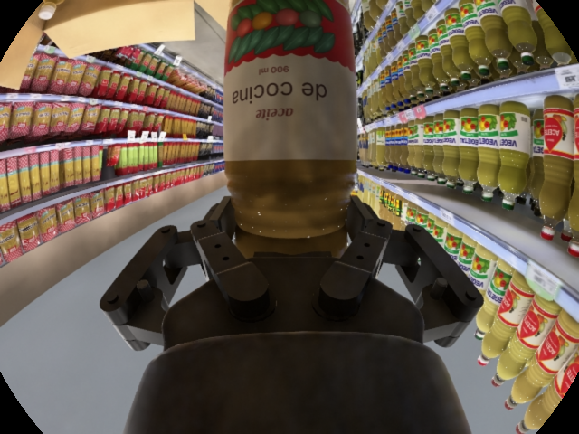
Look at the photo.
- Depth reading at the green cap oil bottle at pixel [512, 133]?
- about 29.4 cm
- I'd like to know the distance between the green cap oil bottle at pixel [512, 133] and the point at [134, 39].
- about 80.0 cm
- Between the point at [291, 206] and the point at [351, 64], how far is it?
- about 8.1 cm
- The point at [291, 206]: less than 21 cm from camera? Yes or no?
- yes
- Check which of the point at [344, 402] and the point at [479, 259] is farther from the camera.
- the point at [479, 259]
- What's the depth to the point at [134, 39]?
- about 26.5 cm
